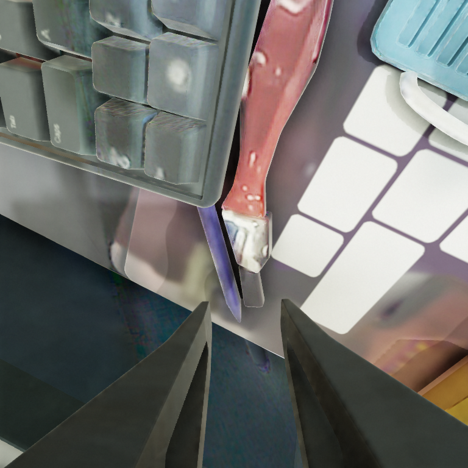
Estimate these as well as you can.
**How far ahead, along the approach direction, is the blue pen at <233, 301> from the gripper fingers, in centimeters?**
3.9 centimeters

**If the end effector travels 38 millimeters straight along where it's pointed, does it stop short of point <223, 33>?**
nope

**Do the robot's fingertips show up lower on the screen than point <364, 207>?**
yep

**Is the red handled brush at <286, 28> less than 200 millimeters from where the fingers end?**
yep

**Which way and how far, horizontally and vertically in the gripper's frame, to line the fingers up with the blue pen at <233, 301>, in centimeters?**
left 0.5 centimeters, down 2.8 centimeters

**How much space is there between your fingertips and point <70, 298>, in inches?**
5.3 inches

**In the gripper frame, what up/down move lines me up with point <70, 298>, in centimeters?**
down 4.5 centimeters

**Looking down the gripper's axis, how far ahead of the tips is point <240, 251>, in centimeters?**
3.2 centimeters

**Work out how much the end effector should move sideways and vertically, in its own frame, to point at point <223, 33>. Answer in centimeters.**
left 0.8 centimeters, up 9.3 centimeters

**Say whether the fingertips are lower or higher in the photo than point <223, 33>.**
lower

